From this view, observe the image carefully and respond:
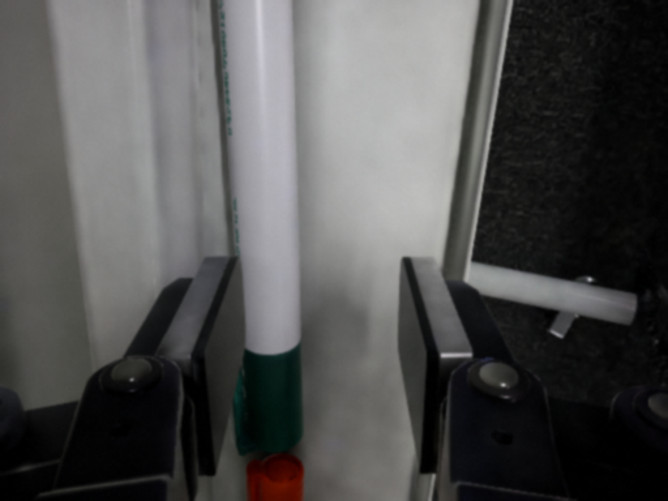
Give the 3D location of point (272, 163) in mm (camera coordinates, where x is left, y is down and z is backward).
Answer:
(15, -21, -153)

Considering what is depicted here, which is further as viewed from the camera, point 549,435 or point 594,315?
point 594,315

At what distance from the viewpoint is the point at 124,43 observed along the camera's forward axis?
0.454 feet

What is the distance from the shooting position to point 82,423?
0.235ft

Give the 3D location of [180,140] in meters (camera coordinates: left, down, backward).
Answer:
(0.040, -0.028, -0.162)

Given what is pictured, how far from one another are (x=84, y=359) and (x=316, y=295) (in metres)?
0.538

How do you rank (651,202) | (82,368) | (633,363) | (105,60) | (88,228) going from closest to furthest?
(105,60)
(88,228)
(82,368)
(651,202)
(633,363)

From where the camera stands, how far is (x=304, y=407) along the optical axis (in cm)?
19.9

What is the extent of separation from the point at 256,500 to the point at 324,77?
13.5 centimetres

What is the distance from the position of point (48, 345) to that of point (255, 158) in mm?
515

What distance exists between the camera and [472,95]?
146 mm

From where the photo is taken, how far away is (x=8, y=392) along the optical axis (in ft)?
0.255

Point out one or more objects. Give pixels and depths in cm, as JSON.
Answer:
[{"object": "marker", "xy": [262, 54], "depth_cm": 14.2}]

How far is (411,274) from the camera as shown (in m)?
0.112

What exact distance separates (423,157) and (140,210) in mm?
71

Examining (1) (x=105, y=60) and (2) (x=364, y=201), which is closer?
(1) (x=105, y=60)

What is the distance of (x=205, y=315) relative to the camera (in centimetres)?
9.7

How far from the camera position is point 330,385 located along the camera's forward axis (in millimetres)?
193
